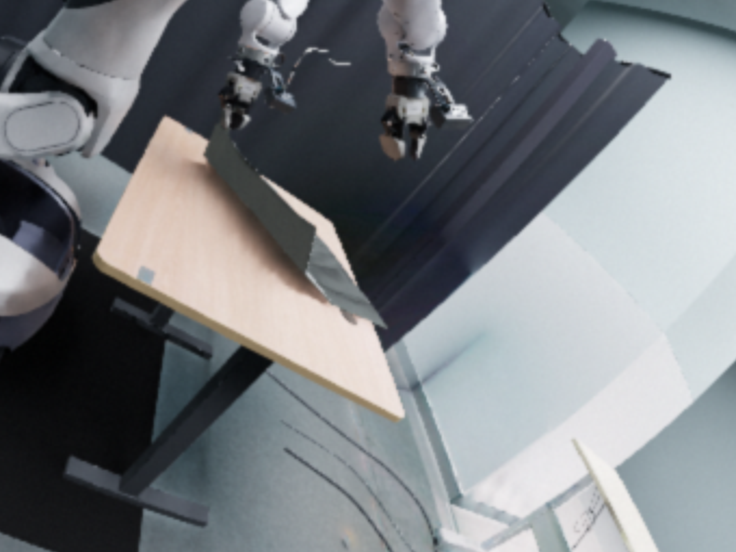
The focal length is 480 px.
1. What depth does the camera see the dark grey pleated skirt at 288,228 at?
87.3 cm
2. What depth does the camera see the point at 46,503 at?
74.3 cm
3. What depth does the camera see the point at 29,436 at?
82.2 cm
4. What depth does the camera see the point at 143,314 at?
141.0 cm
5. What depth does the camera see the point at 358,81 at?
203.7 cm
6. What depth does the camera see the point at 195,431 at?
82.6 cm
